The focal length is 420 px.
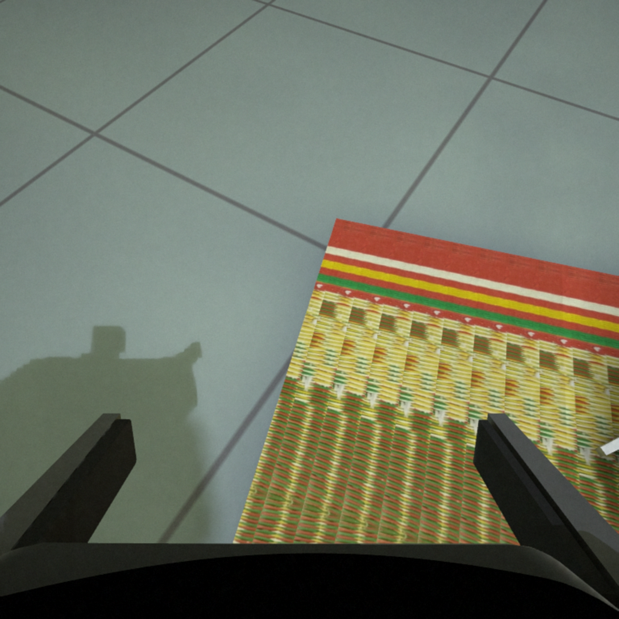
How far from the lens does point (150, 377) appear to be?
0.491 meters

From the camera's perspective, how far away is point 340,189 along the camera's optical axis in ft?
2.101

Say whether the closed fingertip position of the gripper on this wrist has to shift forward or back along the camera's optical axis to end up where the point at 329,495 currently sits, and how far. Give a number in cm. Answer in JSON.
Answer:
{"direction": "forward", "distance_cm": 32.4}

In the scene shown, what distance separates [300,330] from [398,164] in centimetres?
32.9

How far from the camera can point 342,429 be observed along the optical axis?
45.9 centimetres

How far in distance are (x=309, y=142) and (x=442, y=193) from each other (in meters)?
0.230

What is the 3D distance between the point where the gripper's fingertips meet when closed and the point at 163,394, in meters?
0.417

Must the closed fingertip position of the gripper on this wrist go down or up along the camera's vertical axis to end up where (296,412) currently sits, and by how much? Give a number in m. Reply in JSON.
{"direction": "down", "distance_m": 0.082}

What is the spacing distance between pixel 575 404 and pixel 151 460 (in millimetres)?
466

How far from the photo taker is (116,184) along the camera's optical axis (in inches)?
25.42

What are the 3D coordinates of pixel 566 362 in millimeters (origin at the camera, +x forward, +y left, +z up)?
(497, -301, -62)

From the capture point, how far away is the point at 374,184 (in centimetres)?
64.4

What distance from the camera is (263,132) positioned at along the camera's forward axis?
2.314 ft

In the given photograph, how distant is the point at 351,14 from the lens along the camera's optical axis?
2.933ft

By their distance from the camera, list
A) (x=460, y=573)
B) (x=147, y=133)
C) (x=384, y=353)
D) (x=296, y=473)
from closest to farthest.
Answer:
1. (x=460, y=573)
2. (x=296, y=473)
3. (x=384, y=353)
4. (x=147, y=133)

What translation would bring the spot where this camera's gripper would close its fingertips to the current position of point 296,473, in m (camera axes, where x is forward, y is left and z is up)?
(0.334, 0.012, -0.137)

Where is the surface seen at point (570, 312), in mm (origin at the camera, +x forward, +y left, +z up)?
(531, -326, -4)

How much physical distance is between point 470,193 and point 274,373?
0.402 metres

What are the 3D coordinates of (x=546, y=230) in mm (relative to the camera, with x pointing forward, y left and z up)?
(599, -334, 111)

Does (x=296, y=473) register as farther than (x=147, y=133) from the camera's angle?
No

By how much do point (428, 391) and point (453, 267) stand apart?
0.590 feet

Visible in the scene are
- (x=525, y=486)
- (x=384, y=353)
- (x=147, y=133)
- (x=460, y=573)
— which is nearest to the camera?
(x=460, y=573)

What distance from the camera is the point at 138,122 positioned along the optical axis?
718 mm

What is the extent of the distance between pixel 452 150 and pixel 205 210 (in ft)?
1.323

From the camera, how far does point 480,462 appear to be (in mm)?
99

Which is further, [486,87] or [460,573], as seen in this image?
[486,87]

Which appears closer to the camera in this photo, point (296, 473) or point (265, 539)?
point (265, 539)
